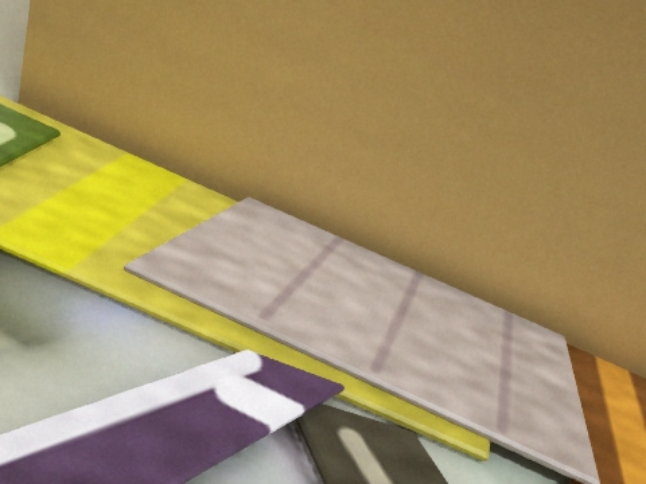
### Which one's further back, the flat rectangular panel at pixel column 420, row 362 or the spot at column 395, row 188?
The spot at column 395, row 188

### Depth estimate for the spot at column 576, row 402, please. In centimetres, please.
24 centimetres

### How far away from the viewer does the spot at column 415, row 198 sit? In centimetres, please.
27 centimetres

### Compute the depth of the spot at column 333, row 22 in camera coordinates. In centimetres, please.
26 centimetres

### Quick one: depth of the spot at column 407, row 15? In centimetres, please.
25 centimetres

